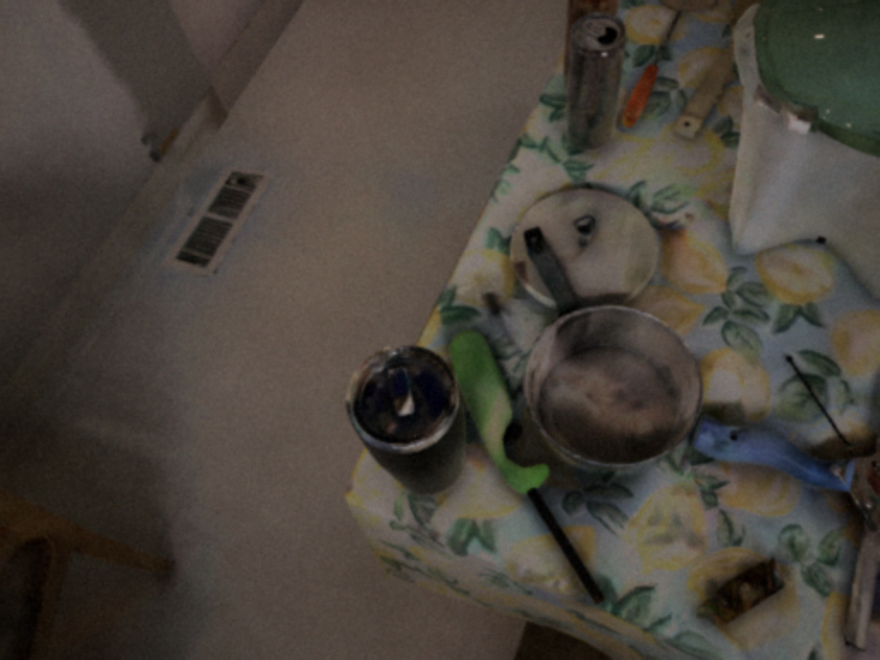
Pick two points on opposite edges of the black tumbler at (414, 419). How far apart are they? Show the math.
Actual size ≈ 8.2 cm
Opposite edges: (364, 445), (460, 397)
Size in the image = sqrt((460 - 364)^2 + (445 - 397)^2) = 107 px
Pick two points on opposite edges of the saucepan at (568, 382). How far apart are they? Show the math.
Actual size ≈ 14.2 cm
Opposite edges: (536, 425), (625, 307)
Size in the image = sqrt((625 - 536)^2 + (425 - 307)^2) = 148 px
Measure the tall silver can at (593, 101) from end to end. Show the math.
Actual size ≈ 15.4 cm
Opposite edges: (591, 151), (598, 12)
Size in the image = sqrt((598 - 591)^2 + (151 - 12)^2) = 139 px
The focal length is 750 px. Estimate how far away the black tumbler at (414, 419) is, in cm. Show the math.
Distance = focal length * actual size / size in the image = 750 * 8.2 / 107 = 57.5 cm
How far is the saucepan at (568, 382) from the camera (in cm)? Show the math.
Distance = focal length * actual size / size in the image = 750 * 14.2 / 148 = 72.0 cm
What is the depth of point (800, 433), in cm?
69.1
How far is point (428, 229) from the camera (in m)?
1.791
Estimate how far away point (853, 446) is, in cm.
68.1
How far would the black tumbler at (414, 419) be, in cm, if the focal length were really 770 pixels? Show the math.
Distance = focal length * actual size / size in the image = 770 * 8.2 / 107 = 59.0 cm
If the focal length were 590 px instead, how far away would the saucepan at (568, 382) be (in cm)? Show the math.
Distance = focal length * actual size / size in the image = 590 * 14.2 / 148 = 56.6 cm
